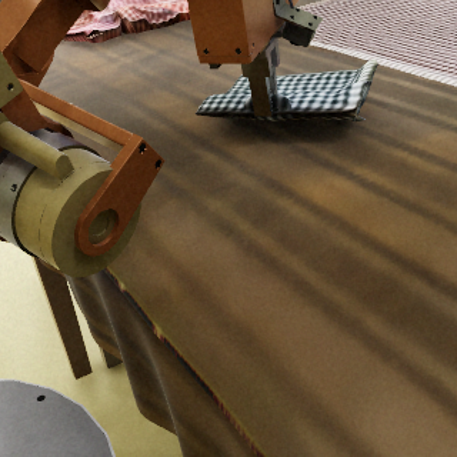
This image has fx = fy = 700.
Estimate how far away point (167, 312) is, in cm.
44.3
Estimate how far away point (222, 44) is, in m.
0.529
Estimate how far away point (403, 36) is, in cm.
87.4
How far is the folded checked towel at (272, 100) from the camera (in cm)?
65.5
